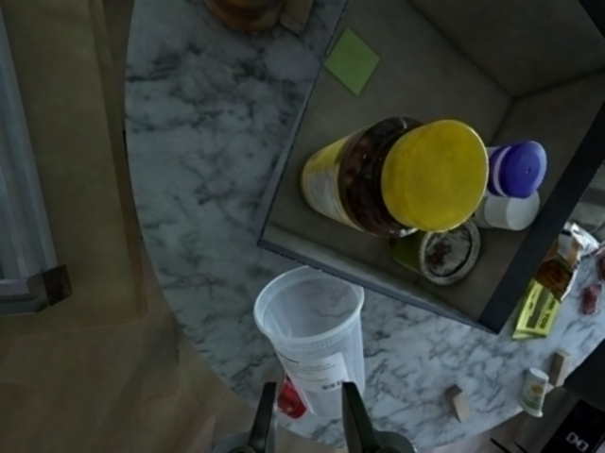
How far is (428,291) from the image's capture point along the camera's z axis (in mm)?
296

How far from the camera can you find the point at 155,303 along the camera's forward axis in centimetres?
95.1

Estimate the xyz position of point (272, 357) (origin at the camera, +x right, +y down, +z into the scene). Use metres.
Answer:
(-0.042, 0.183, 0.290)

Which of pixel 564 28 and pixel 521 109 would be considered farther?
pixel 521 109

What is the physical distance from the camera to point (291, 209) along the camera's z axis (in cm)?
25.5

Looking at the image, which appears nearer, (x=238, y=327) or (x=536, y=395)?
(x=238, y=327)

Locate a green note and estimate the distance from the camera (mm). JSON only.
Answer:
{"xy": [361, 61], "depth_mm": 238}

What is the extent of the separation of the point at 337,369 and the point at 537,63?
1.338 feet

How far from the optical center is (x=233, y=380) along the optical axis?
283 mm

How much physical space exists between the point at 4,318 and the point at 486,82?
659 mm

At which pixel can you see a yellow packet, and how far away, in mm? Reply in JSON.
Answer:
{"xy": [519, 336], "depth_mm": 407}

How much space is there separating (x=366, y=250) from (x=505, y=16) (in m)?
0.290

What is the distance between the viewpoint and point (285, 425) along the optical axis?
318 millimetres

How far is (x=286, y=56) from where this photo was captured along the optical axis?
22.3 cm

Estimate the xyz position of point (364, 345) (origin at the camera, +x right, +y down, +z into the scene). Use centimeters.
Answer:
(9.7, 18.7, 32.4)

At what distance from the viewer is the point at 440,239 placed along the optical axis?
0.270 meters

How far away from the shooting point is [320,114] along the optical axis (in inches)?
9.49

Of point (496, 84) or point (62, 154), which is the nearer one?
point (62, 154)

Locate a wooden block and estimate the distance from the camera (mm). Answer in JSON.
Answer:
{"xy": [559, 369], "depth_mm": 442}

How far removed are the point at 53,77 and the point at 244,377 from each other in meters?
0.401
